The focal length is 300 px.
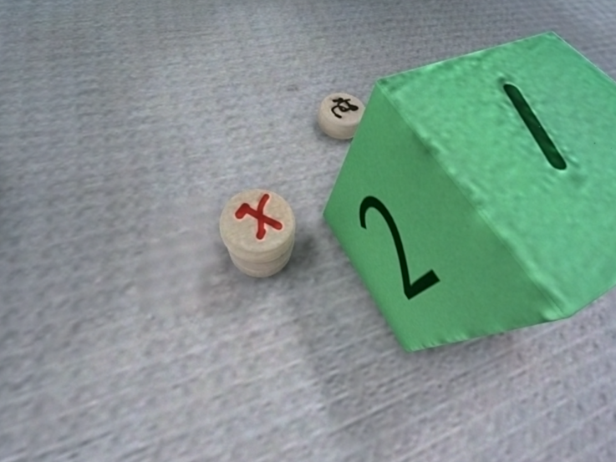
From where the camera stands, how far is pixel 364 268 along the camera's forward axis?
116 millimetres

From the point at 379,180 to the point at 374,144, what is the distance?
0.01 m

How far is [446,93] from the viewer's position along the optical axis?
7.8cm

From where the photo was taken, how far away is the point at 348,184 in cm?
10.5

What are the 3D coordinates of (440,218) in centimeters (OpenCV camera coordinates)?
(3.1, -0.3, 7.2)

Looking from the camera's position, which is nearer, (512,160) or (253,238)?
(512,160)

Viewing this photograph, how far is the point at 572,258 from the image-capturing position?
0.194 feet

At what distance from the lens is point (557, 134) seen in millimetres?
76

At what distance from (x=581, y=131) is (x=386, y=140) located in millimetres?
47

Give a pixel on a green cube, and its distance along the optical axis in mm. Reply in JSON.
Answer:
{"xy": [448, 210], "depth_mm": 70}

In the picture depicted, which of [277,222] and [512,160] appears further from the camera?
[277,222]

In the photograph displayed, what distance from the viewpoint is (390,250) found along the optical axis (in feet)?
0.31

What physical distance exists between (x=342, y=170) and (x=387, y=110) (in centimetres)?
3.2

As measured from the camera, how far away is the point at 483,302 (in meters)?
0.07

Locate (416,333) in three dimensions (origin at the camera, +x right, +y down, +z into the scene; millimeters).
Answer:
(36, 35, 99)

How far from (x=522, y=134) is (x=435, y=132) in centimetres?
2.2

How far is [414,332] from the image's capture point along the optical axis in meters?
0.10

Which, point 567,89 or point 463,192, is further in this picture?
point 567,89
